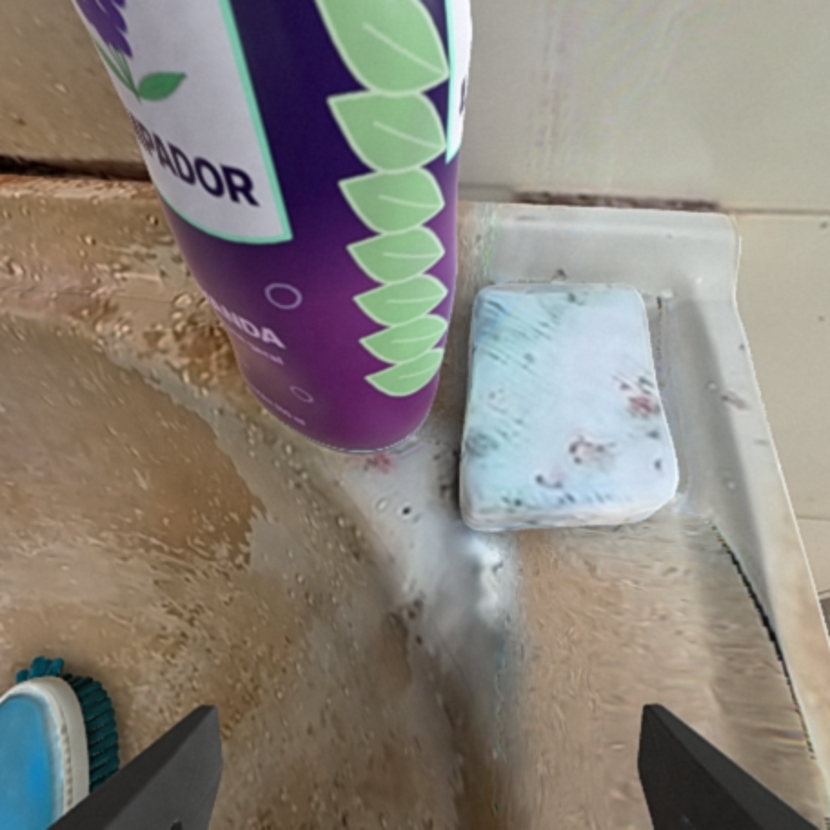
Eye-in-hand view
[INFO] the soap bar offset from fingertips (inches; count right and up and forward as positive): (+1.2, +1.8, +3.0)
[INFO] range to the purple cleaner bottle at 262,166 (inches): 3.0
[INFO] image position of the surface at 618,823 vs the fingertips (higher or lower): lower
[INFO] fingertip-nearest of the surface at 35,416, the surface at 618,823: surface at 618,823
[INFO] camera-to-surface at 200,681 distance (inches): 11.5
